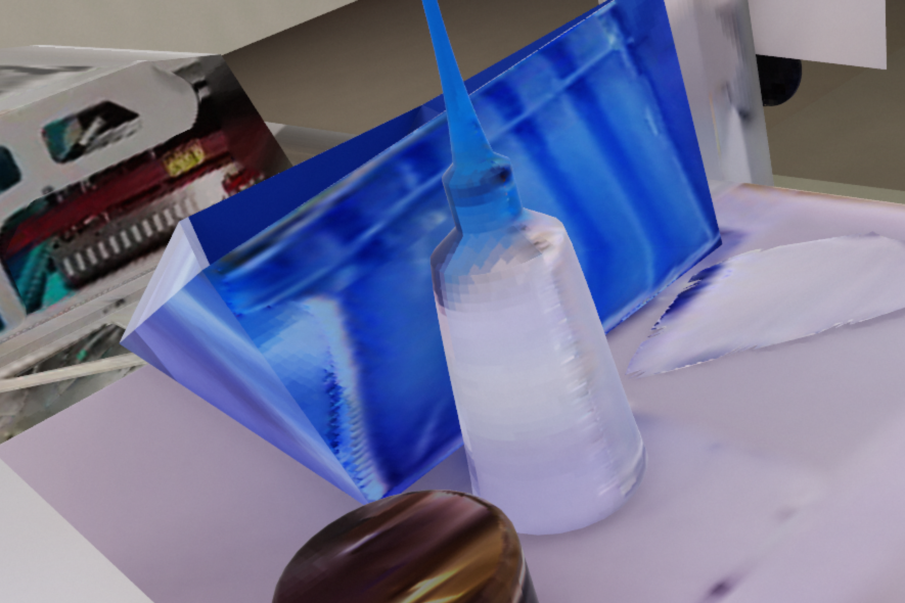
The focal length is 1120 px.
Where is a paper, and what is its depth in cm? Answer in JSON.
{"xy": [742, 282], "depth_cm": 48.9}
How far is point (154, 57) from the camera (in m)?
1.88
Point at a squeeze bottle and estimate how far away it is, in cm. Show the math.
Location: (527, 445)
Opposite edges: (491, 231), (575, 529)
Size in the image = √((575 - 491)² + (529 - 231)²) = 310 px
Real size ≈ 10.3 cm
Distance = focal length · real size / size in the image = 1120 · 10.3 / 310 = 37.2 cm
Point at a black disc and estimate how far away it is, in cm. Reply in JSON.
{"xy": [772, 74], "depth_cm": 59.7}
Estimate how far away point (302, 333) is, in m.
0.35
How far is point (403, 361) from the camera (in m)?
0.39
